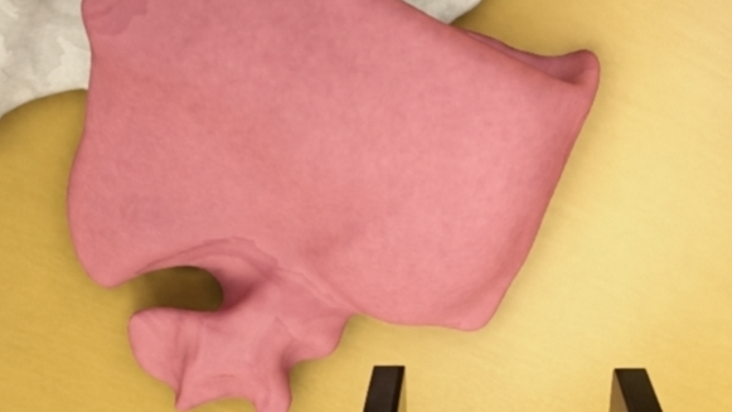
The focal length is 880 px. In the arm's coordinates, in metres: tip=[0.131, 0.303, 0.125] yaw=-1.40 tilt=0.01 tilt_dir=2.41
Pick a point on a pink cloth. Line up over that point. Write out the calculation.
Pink cloth: pixel (459, 145)
Going straight down, the gripper lands at: (495, 216)
Offset right in the picture ≈ -0.012 m
Offset up in the picture ≈ 0.026 m
Picture right, in the arm's axes = (cos(yaw), sin(yaw)) = (cos(-1.40), sin(-1.40)) = (0.170, -0.985)
Picture up, in the arm's axes = (-sin(yaw), cos(yaw)) = (0.985, 0.170)
Move = offset right × picture right + offset up × picture up = -0.012 × (0.170, -0.985) + 0.026 × (0.985, 0.170) = (0.024, 0.016) m
Target = tip + move = (0.131, 0.303) + (0.024, 0.016) = (0.155, 0.319) m
Distance to move = √(0.024² + 0.016²) = 0.029 m
Lined up before moving (within 0.02 m)? 0.029 ≥ 0.02, so no
